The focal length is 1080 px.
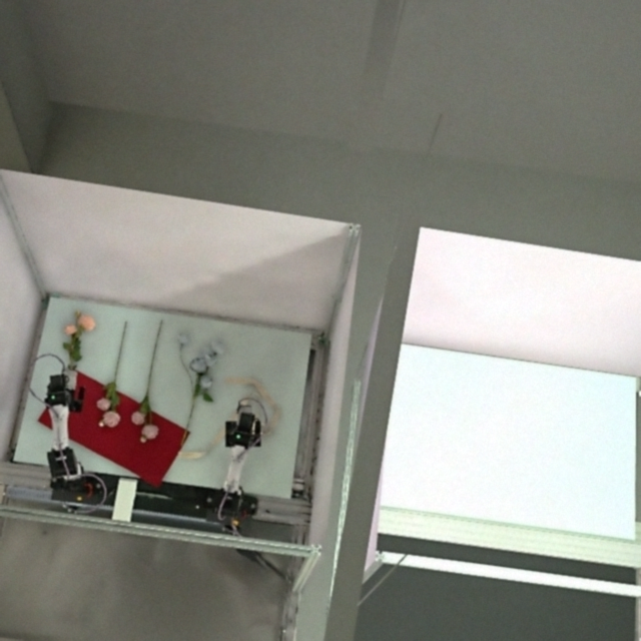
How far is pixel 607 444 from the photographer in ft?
14.810

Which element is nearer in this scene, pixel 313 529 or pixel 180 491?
pixel 313 529

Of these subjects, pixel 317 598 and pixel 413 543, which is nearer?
pixel 413 543

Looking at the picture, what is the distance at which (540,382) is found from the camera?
4.590m

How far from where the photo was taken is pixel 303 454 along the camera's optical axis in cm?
444.1

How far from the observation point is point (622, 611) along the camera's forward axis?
170.10 inches

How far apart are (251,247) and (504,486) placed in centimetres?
145.1

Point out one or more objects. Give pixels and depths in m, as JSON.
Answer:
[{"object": "orange flower", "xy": [70, 329], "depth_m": 4.457}, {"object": "pink flower", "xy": [148, 430], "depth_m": 4.320}, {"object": "cream ribbon", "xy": [271, 402], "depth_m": 4.458}, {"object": "grey-blue flower", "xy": [195, 365], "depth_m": 4.385}]

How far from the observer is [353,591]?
2304 mm

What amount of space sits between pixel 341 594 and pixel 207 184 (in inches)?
144.40

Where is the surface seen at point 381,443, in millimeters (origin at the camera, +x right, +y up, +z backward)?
(136, -275, -2427)

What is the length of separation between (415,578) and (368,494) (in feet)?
6.692

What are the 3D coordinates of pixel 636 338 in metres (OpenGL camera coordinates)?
(1.259, -0.070, -4.315)

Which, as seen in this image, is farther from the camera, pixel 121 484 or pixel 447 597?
pixel 447 597

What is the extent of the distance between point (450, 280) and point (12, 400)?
1808mm

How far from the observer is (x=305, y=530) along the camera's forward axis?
4.284 meters

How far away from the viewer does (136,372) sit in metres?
4.458

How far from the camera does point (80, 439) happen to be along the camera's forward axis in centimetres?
433.0
